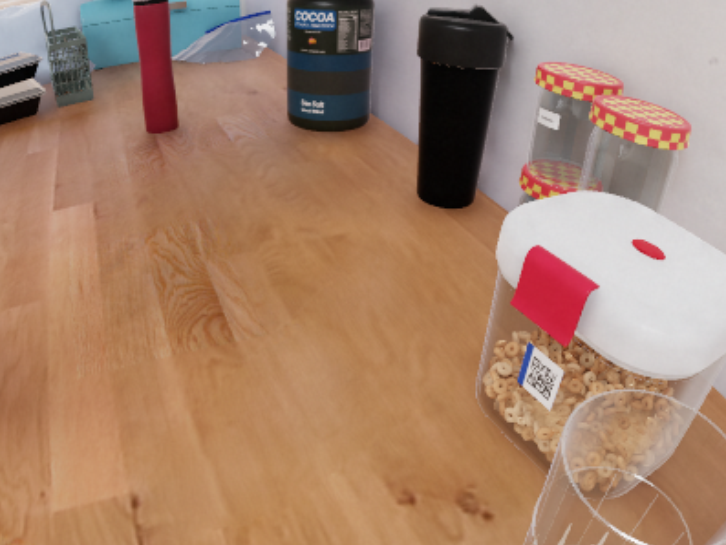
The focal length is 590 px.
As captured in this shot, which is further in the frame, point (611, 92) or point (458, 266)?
point (458, 266)

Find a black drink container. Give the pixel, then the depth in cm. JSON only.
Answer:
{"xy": [445, 163], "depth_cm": 63.8}

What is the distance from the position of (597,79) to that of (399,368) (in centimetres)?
28.9

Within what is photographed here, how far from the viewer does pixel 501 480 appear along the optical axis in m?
0.35

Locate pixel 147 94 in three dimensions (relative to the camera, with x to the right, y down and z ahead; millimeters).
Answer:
(-325, -279, 837)

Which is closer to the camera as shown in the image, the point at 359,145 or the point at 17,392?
the point at 17,392

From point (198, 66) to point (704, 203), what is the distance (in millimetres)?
1150

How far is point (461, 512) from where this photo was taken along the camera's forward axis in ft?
1.08

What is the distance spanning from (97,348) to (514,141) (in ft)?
1.57

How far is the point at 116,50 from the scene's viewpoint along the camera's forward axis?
4.224 feet

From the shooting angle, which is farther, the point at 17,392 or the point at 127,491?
the point at 17,392

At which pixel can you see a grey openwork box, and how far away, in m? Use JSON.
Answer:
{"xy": [75, 94], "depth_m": 1.040}

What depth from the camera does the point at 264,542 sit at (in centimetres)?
30.5

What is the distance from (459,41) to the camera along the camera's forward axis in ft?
1.82

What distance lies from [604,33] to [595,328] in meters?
0.33

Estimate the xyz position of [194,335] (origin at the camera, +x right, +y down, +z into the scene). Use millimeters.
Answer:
(-135, 49, 460)

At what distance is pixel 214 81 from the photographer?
1.15 meters

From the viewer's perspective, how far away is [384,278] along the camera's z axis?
541 millimetres

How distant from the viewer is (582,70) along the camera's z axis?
18.76 inches
